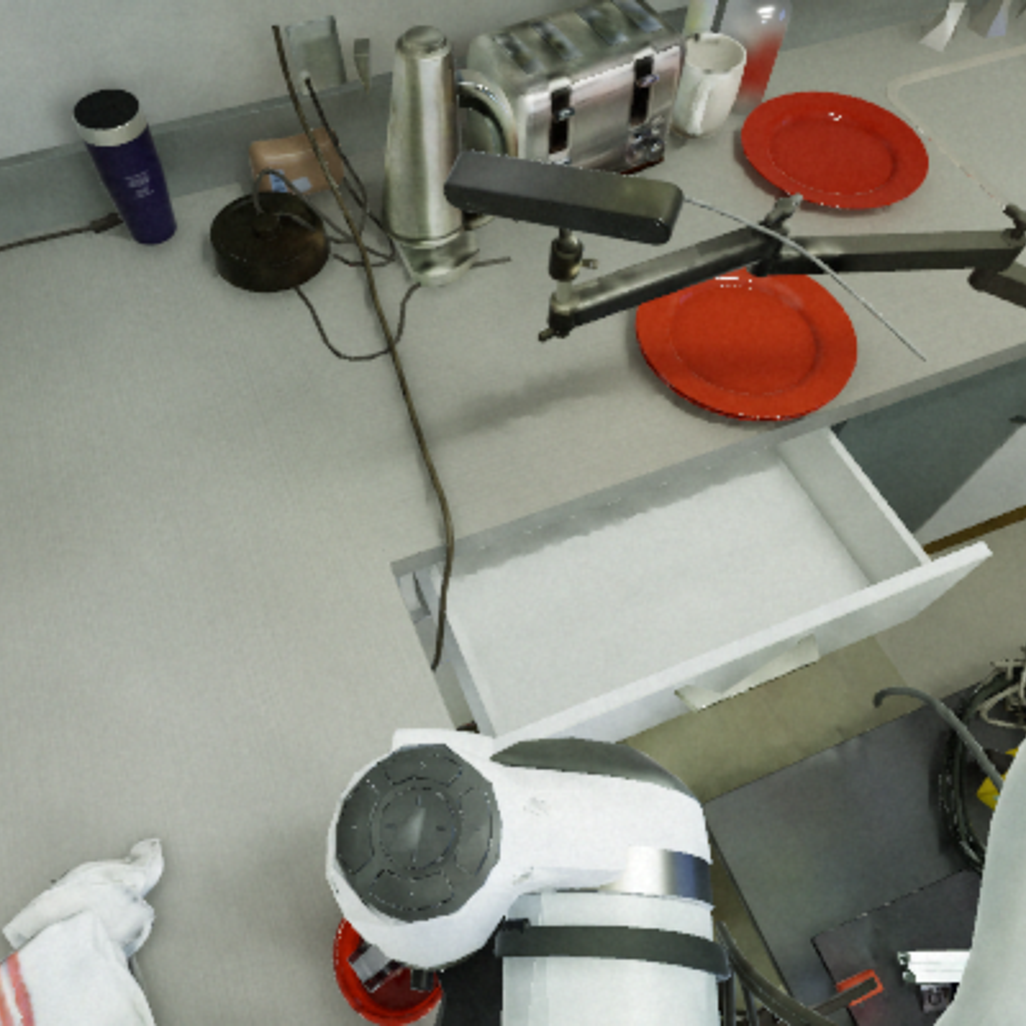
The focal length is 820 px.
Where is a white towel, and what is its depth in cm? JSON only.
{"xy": [88, 927], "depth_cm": 64.0}
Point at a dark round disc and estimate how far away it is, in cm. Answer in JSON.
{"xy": [247, 250], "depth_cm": 104.4}
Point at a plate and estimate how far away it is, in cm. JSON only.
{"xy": [881, 157], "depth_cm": 119.3}
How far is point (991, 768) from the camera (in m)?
0.81
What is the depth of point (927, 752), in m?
0.89
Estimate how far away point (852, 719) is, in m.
1.68
